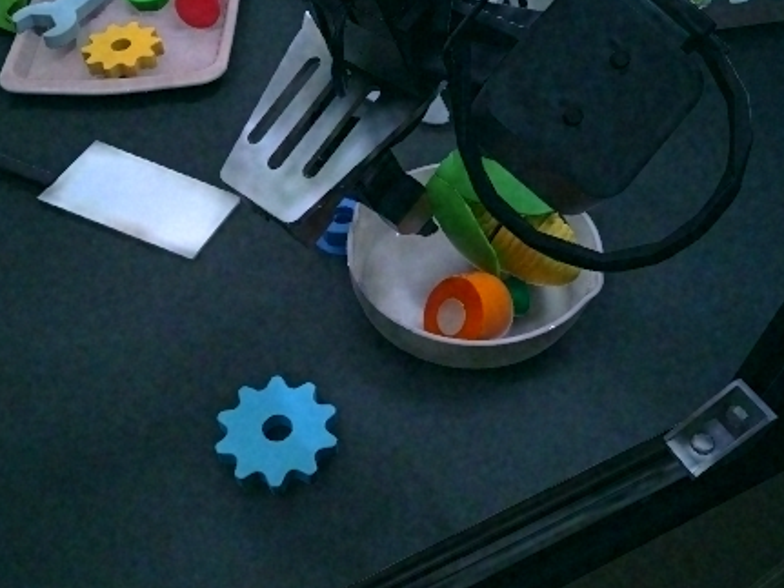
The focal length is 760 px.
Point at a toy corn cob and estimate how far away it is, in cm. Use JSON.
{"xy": [466, 241], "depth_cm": 34.1}
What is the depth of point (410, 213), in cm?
29.8
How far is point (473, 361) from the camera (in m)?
0.33
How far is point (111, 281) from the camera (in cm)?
39.5
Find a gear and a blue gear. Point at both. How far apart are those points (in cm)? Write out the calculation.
Gear: pixel (104, 59), depth ≈ 49.2 cm
Blue gear: pixel (321, 443), depth ≈ 32.0 cm
Gap in the image plane ≈ 26.8 cm
Depth gap = 49.2 - 32.0 = 17.2 cm
Straight-line distance = √(gap in the image plane² + depth gap²) = √(26.8² + 17.2²) = 31.8 cm
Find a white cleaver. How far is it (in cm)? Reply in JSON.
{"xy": [173, 208], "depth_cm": 41.9}
